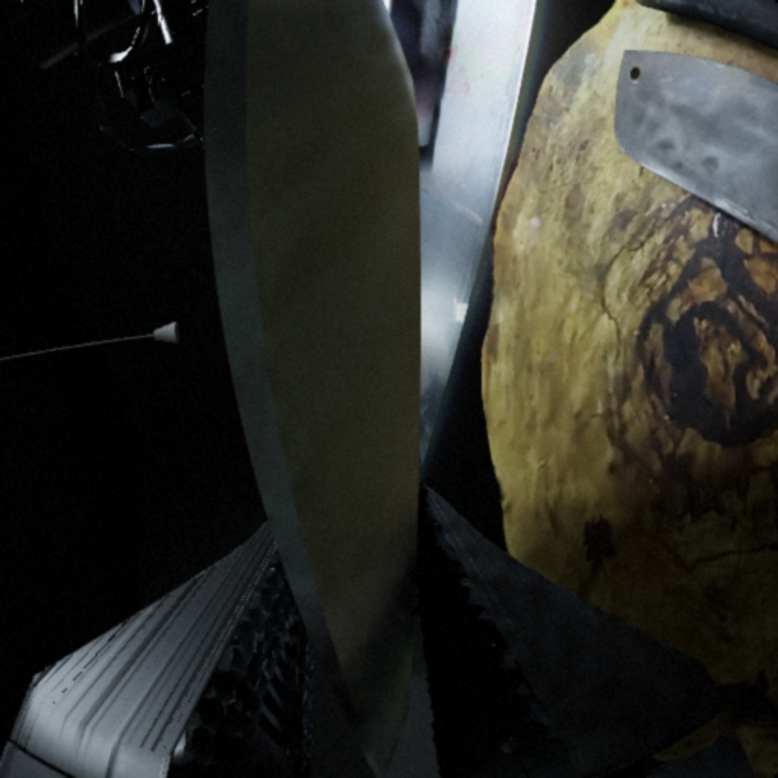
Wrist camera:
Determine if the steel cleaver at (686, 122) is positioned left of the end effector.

no

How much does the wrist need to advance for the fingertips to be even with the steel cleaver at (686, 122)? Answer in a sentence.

For the fingertips to be even with the steel cleaver at (686, 122), the arm must advance 136 millimeters.

